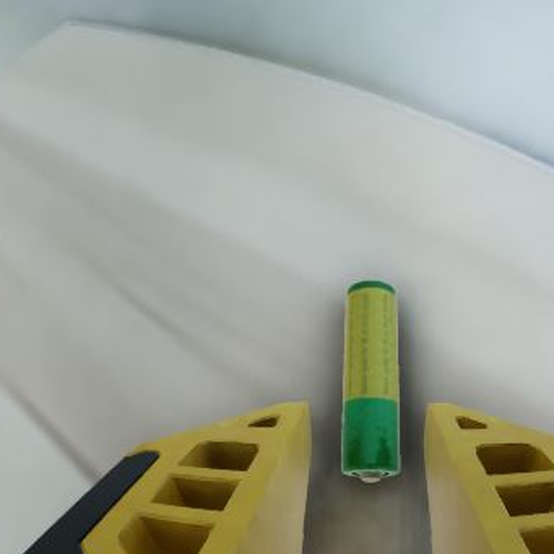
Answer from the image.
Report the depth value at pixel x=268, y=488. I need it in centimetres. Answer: 6.1
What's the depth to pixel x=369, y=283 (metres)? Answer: 0.117
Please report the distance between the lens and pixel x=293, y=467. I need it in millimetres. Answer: 79
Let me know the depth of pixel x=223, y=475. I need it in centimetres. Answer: 6.4
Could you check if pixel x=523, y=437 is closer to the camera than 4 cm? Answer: no
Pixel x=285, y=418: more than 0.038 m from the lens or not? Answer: yes
